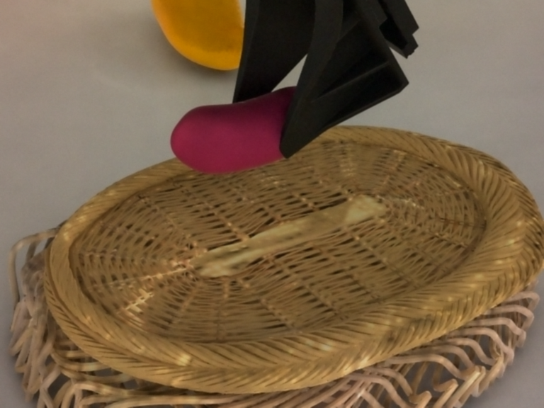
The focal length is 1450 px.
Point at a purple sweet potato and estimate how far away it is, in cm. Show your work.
Location: (199, 144)
Edges: (230, 103), (245, 169)
Size in the image = sqrt((245 - 230)^2 + (169 - 103)^2) = 68 px
Physical size: about 3.8 cm
Depth = focal length * physical size / size in the image = 1450 * 3.8 / 68 = 81.0 cm
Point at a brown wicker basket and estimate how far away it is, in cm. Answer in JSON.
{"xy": [380, 248], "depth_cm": 79.8}
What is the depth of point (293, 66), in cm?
85.0
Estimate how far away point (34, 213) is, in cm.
92.3
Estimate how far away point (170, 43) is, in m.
1.143
